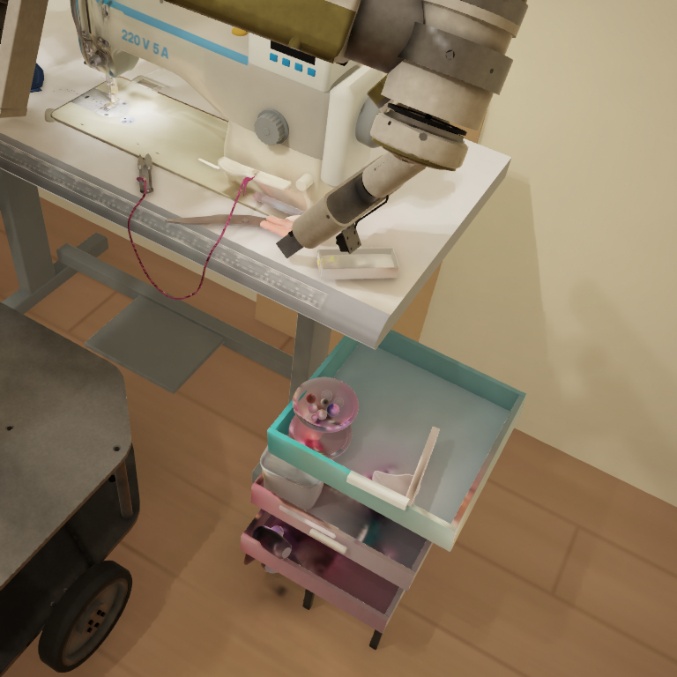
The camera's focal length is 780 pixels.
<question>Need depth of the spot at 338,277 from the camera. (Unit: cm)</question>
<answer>110.9 centimetres</answer>
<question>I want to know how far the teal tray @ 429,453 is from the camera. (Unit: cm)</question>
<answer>115.3 centimetres</answer>
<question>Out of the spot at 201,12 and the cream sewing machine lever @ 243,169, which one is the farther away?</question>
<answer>the cream sewing machine lever @ 243,169</answer>
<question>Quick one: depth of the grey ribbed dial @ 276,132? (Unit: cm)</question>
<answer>111.7 centimetres</answer>
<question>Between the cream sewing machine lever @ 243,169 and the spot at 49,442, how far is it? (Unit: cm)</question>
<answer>55.5 centimetres</answer>
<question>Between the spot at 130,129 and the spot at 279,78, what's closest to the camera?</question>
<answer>the spot at 279,78</answer>
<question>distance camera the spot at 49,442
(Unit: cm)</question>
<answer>129.1 centimetres</answer>
